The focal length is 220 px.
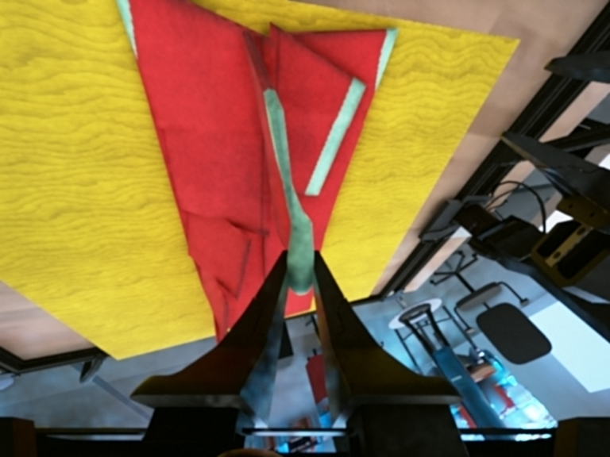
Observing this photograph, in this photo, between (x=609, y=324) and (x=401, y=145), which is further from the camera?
(x=609, y=324)

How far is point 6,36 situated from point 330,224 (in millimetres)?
279

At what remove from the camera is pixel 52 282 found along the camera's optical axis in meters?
0.23

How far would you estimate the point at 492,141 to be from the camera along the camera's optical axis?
40.4 cm

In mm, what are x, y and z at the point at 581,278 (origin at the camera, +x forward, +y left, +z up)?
(132, -163, -29)

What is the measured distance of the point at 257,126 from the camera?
140 mm

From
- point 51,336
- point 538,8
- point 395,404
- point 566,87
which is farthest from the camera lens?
point 51,336

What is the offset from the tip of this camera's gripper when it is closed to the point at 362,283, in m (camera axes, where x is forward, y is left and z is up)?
(0.332, -0.120, -0.097)

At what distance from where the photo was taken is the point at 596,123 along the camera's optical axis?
3.035 ft

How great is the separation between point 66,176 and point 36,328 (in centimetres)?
41.1

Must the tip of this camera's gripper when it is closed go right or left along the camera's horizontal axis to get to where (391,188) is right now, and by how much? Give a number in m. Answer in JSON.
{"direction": "right", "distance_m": 0.112}

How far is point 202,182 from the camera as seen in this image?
177 millimetres

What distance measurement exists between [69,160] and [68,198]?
0.04m

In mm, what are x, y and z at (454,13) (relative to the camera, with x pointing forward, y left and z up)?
(245, -164, 236)

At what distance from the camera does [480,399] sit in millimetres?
1402

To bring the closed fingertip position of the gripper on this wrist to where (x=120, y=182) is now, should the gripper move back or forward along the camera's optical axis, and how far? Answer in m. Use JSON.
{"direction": "forward", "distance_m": 0.058}

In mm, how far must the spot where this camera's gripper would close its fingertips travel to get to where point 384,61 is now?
165

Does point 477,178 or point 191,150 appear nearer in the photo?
point 191,150

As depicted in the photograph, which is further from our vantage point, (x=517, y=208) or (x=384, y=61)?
(x=517, y=208)

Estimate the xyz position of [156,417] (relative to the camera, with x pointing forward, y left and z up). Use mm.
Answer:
(61, 41, -52)

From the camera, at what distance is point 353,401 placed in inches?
2.25

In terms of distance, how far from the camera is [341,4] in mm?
212

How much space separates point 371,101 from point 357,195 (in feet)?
0.36

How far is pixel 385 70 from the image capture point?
18.5cm

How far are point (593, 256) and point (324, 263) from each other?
0.18 m

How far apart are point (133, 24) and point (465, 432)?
23.1 centimetres

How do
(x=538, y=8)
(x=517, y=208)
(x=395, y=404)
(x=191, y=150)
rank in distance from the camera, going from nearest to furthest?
(x=395, y=404) < (x=191, y=150) < (x=538, y=8) < (x=517, y=208)
